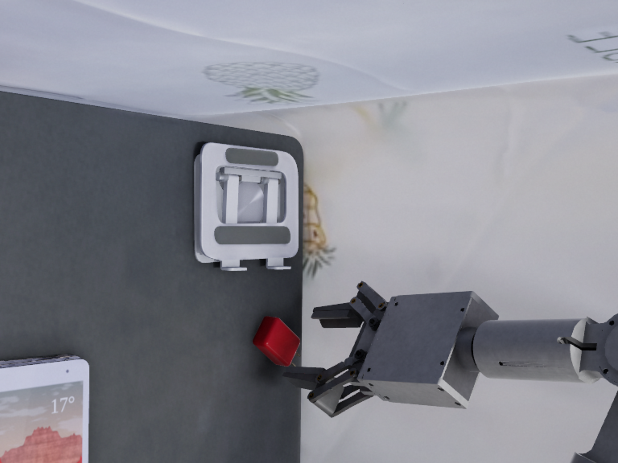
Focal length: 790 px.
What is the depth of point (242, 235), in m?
0.804
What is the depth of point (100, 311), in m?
0.707
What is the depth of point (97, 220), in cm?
70.4
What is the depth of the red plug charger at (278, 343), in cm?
87.6
